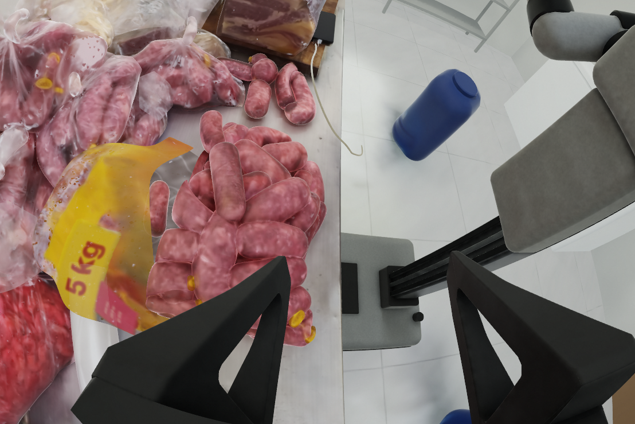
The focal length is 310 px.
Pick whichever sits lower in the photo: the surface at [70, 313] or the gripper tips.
The surface at [70, 313]
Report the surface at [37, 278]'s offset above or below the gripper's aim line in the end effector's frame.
Down: 134 millimetres
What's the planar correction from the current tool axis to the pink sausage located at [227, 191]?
Left: 157 millimetres, down: 77 millimetres
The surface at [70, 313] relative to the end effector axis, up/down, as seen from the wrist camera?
Down: 172 millimetres
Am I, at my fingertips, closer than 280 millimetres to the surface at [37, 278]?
Nope
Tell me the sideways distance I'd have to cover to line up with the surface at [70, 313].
Left: 360 millimetres
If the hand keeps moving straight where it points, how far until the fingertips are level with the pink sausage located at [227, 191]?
About 203 millimetres
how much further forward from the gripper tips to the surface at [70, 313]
About 45 millimetres
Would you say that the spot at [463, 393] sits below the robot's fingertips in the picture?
Yep
